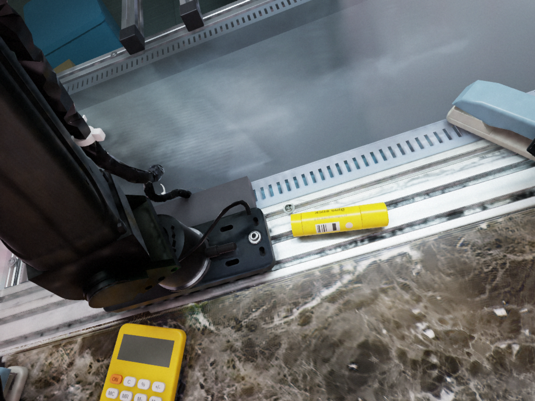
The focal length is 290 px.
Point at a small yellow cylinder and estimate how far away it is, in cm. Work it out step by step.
Pixel: (319, 221)
Endpoints: (291, 225), (388, 213)
Apparent size = sqrt((388 - 291)^2 + (225 - 213)^2) = 98 px
Actual size: about 10.0 cm
Distance from the camera = focal length * actual size / apparent size = 290 * 10.0 / 98 = 29.6 cm
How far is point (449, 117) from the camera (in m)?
0.333
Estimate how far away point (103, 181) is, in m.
0.203
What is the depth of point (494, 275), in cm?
27.0
